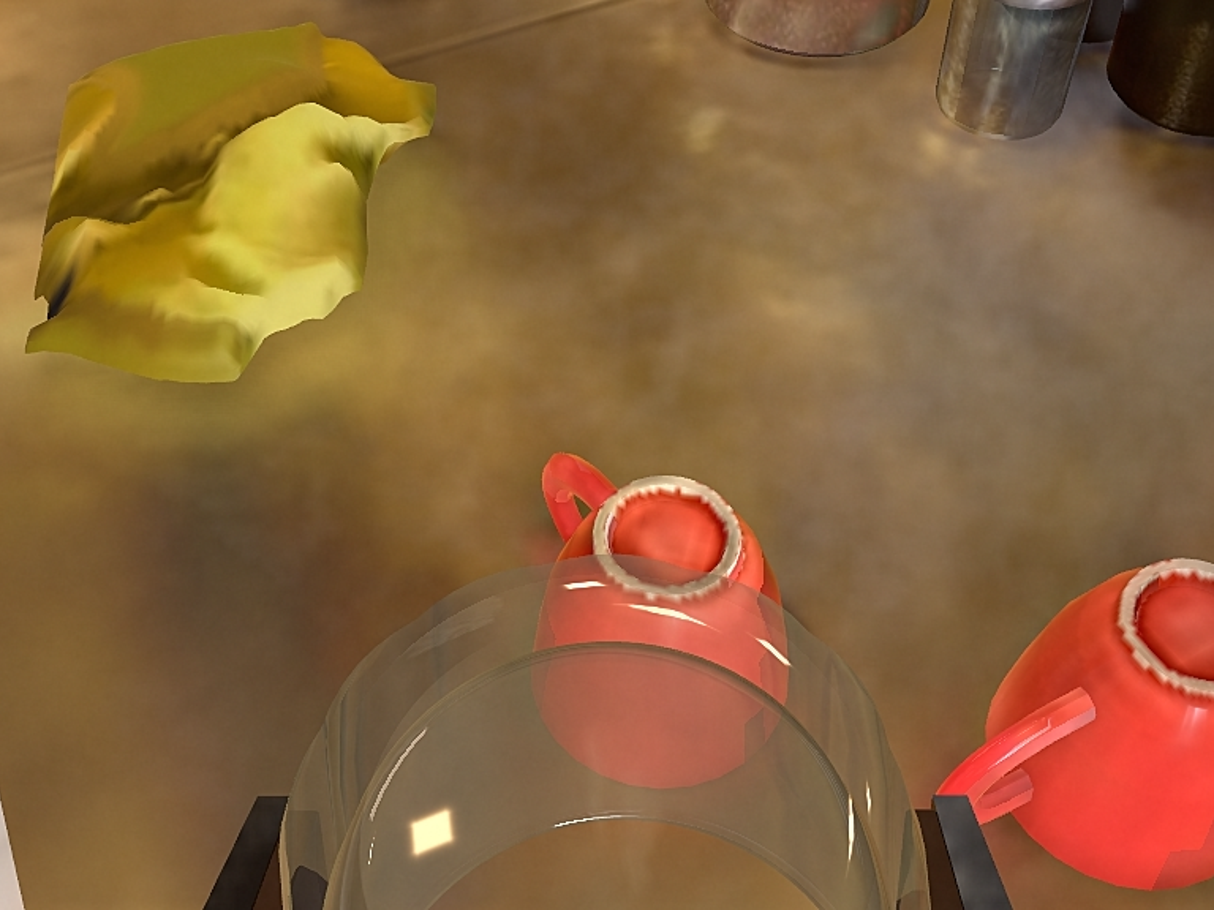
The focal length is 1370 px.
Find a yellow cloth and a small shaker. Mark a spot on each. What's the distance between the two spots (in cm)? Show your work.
Yellow cloth: at (182, 176), depth ≈ 41.5 cm
Small shaker: at (985, 95), depth ≈ 45.9 cm
Gap in the image plane ≈ 25.7 cm
Depth gap = 45.9 - 41.5 = 4.4 cm
Straight-line distance = √(gap in the image plane² + depth gap²) = √(25.7² + 4.4²) = 26.1 cm
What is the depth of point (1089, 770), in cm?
28.7
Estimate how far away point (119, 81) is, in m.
0.443
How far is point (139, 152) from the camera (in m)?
0.416
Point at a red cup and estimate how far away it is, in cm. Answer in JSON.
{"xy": [1123, 740], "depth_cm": 27.9}
